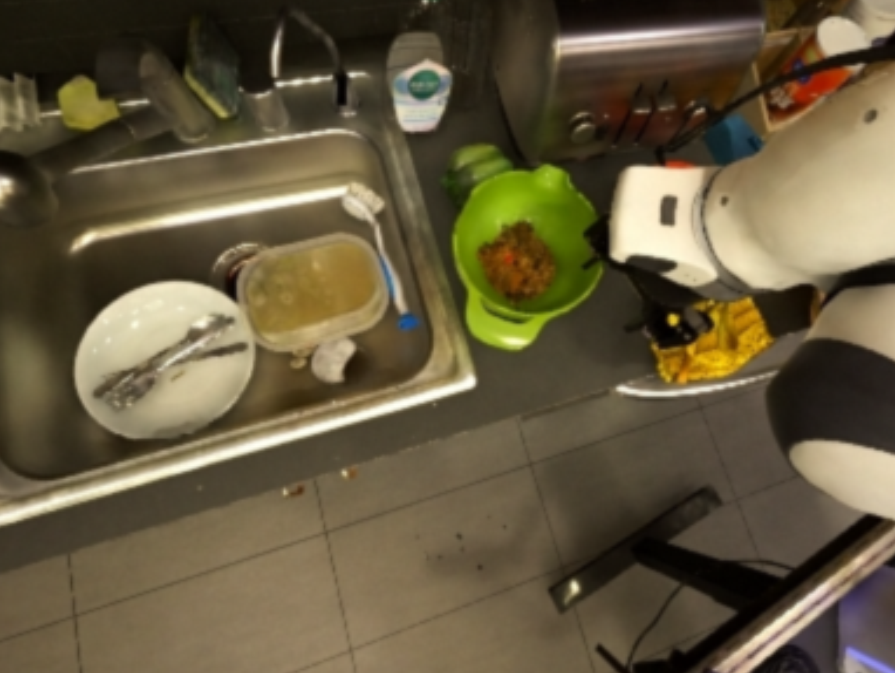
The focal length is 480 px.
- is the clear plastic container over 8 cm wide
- Yes
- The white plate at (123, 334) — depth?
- 66.5 cm
